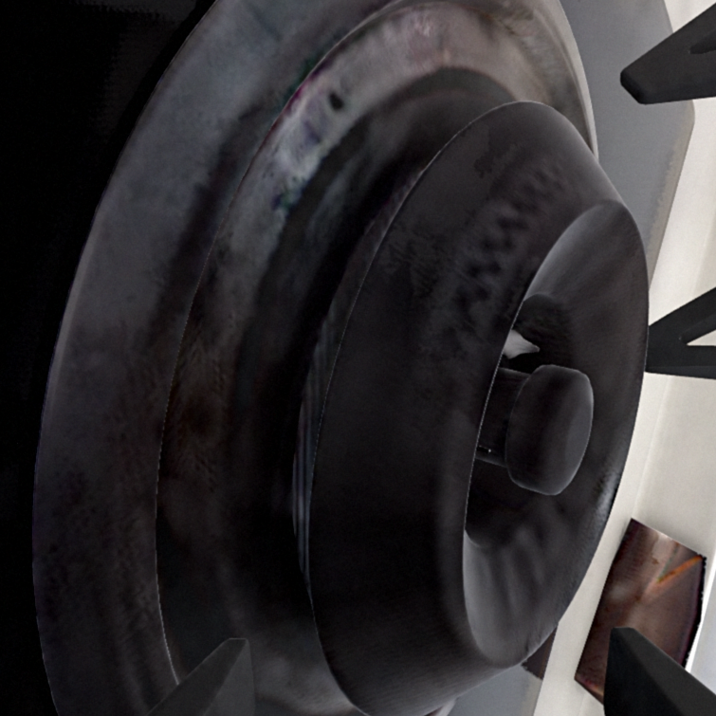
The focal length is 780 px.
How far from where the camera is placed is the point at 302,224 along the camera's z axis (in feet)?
0.438

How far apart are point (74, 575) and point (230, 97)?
0.070 meters

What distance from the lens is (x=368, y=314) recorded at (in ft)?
0.405

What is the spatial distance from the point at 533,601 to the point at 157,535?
9.9 cm

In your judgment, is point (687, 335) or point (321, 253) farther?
point (687, 335)

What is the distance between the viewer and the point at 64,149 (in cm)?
9.9

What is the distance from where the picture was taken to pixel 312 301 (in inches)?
5.45

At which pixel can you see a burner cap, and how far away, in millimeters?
(405, 500), 127 millimeters

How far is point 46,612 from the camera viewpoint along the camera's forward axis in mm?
109

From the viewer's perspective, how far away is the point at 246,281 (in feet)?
0.417

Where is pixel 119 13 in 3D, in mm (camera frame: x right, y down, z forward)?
(-31, -44, 101)

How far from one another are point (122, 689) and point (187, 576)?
19 millimetres

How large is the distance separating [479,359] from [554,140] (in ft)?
0.182

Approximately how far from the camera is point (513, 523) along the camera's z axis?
0.627ft

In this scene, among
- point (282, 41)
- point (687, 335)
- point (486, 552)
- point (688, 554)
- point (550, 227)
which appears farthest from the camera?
point (688, 554)

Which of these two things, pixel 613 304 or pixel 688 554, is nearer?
pixel 613 304

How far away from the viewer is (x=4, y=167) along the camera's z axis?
94 mm

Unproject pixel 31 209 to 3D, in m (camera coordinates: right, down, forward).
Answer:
(-0.040, -0.018, 0.097)
